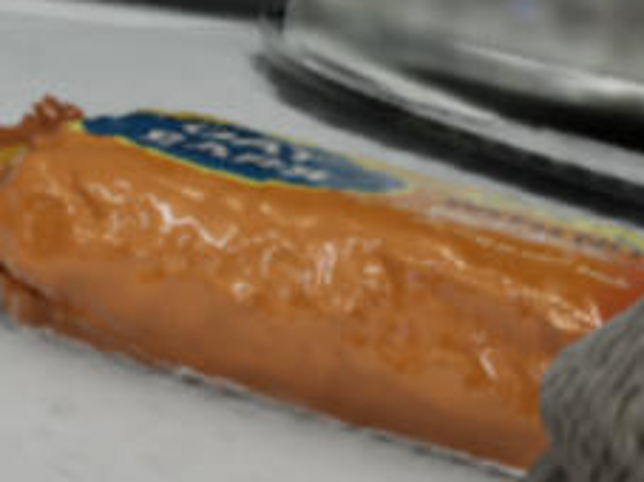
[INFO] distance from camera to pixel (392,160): 40.4 cm
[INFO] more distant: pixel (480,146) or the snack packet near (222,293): Pixel (480,146)
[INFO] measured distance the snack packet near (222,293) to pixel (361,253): 1.7 cm
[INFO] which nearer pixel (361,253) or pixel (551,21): Pixel (361,253)
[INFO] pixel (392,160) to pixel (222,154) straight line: 18.2 cm
